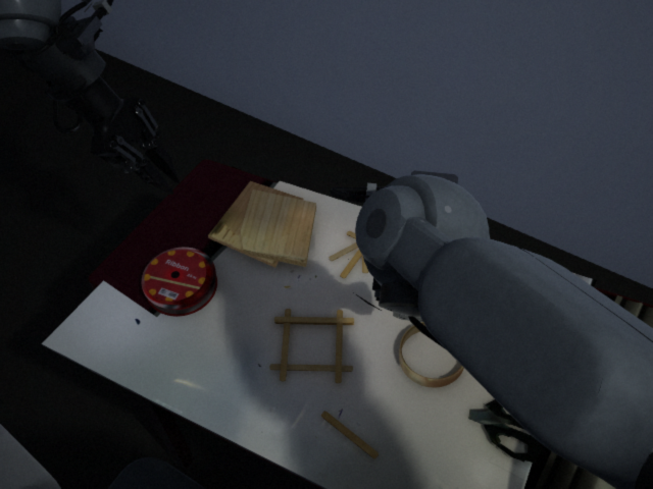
Estimate depth: the beige tape roll at pixel 438,381. Reply in plain English. The beige tape roll at pixel 438,381 sits 934 millimeters from the camera.
Estimate depth: the wooden panel at pixel 291,230. Reply in plain English. The wooden panel at pixel 291,230 sits 1090 millimeters from the camera.
Estimate depth: the spot at 34,163. Reply in plain English. The spot at 34,163 sits 2186 millimeters from the camera.
Estimate depth: the popsicle stick at pixel 293,321. Reply in plain English. The popsicle stick at pixel 293,321 sits 1007 millimeters from the camera.
